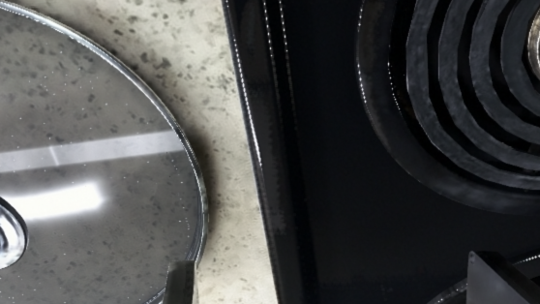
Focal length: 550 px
[request] What's the z-distance of the glass lid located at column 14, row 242 from the camera?
[reply] ~0.308 m
[request] Which way is the glass lid, left or right of the gripper jaws?
[reply] left
[request] What distance lies between point column 372, row 25 and the tips of the gripper?
[reply] ~0.103 m
[request] Estimate the camera's range to point column 210, row 70.
[reply] ~0.287 m
[request] pointing at point column 210, row 70: required horizontal and vertical move
[reply] left by 0.038 m, up by 0.056 m
